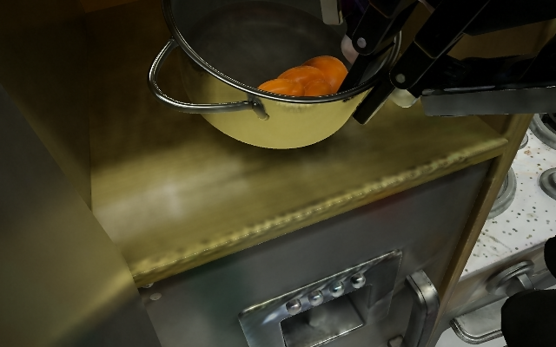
How far away does point (x=454, y=307) sit from the point where this was shot?
Answer: ~0.454 m
How far away does point (x=29, y=340) sit from the point where this was shot?
Answer: ~0.058 m
How far away does point (x=161, y=242) sit from the point where this was shot?
Answer: ~0.220 m
How far away does point (x=235, y=326) sit from the point where this was shot?
Answer: ~0.297 m
How far away does point (x=529, y=55) sit from the point where this was shot?
Answer: ~0.149 m
How far away does point (x=496, y=173) sit from the point where this was shot?
Answer: ~0.269 m
What's the spatial distance between point (x=29, y=340) and point (x=454, y=307)?
Answer: ~0.481 m
